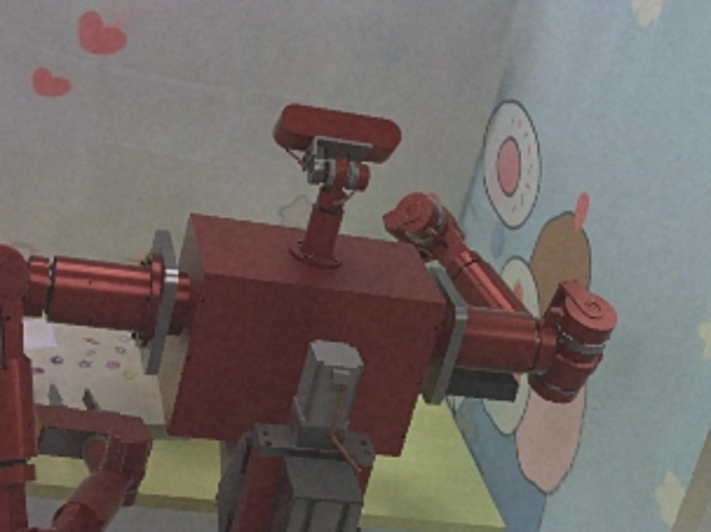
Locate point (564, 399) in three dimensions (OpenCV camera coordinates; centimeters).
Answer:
(28.2, 18.0, 192.2)

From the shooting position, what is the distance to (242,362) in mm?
1712

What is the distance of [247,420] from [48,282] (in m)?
0.30

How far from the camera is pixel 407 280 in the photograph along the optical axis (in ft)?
5.81

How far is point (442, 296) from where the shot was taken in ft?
5.75

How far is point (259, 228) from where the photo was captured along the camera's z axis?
1.80 m

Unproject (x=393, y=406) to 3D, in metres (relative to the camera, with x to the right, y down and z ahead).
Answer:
(0.047, 0.176, 1.788)

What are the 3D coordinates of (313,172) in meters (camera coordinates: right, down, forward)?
(-0.051, -0.113, 1.698)

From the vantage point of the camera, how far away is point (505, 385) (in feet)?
6.13

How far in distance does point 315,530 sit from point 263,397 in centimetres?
21.1

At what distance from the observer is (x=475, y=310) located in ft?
6.07

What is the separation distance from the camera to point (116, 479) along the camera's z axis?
176.6cm

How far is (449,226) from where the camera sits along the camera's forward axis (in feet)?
6.91

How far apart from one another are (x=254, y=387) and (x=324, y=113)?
34.5 cm

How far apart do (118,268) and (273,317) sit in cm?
19.7

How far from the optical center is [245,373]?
172.0 centimetres

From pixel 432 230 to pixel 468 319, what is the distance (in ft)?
0.85

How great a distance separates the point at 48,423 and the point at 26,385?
1.154ft
